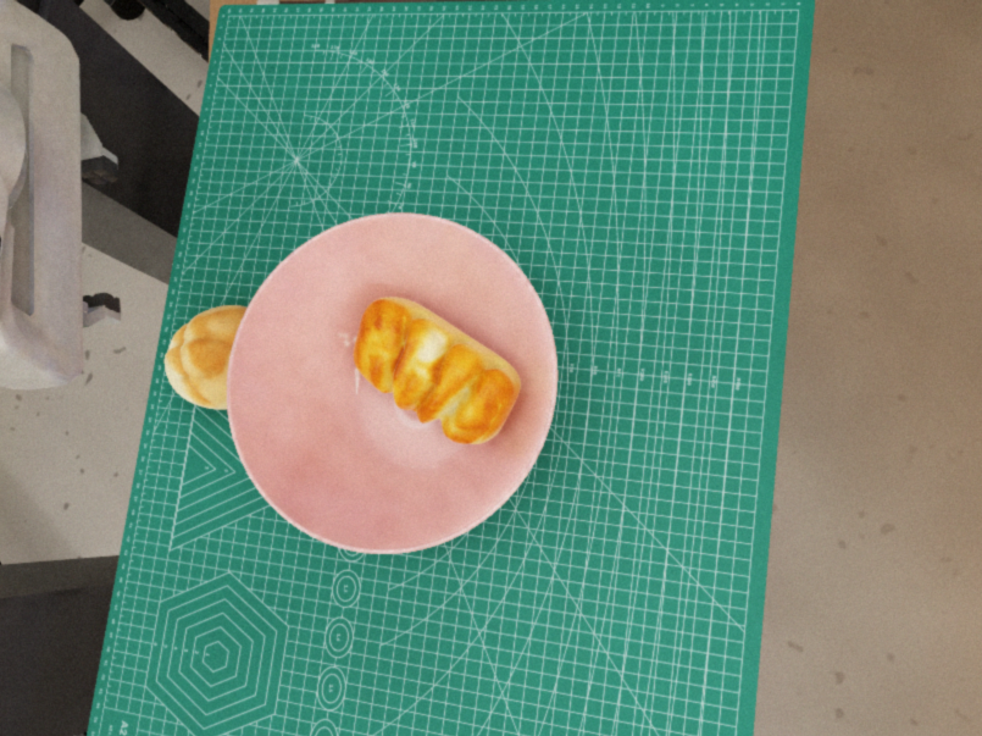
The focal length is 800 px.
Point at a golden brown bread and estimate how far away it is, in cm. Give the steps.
Location: (395, 339)
Edges: (360, 323), (506, 418)
Span in pixels = √((506 − 360)² + (418 − 323)²) = 174 px
True span ≈ 11.4 cm
Depth = focal length × true span / span in pixels = 800 × 11.4 / 174 = 52.4 cm
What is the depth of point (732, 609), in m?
0.49
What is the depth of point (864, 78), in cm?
128.3
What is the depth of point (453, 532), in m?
0.45
